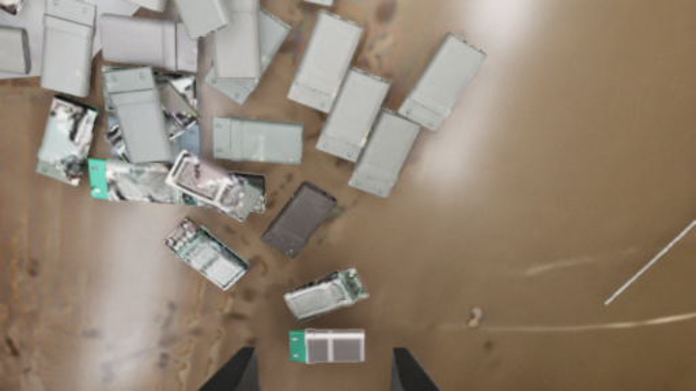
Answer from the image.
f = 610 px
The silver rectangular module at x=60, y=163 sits 12 centimeters from the camera.
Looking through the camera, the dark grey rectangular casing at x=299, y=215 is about 12 centimeters away.
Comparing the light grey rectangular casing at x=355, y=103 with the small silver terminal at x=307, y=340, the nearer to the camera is the light grey rectangular casing.
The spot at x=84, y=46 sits 11 centimeters from the camera.
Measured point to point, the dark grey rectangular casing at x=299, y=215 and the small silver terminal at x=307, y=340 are 3 centimeters apart.
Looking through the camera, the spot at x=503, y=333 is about 14 centimeters away.
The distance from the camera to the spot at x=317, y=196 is 12 centimeters.
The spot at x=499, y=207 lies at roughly 12 centimeters from the camera.
